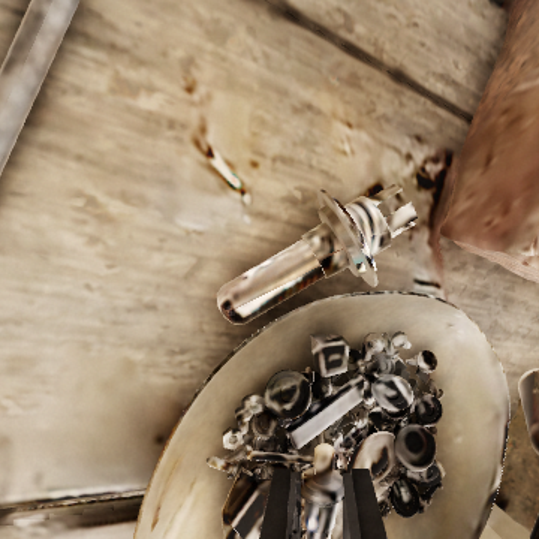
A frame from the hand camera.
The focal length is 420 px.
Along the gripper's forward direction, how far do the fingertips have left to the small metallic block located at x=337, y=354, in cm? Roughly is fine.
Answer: Approx. 3 cm.
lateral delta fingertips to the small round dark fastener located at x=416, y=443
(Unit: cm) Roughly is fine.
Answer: Around 5 cm right.
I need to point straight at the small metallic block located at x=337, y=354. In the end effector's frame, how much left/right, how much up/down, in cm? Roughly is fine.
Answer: Move 1 cm right and 5 cm up.
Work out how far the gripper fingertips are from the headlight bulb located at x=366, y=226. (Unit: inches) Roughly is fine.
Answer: Estimated at 4 in.
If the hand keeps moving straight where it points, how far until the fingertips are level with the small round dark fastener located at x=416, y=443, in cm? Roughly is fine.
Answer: About 6 cm, forward only.
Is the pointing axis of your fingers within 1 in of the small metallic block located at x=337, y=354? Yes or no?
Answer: no
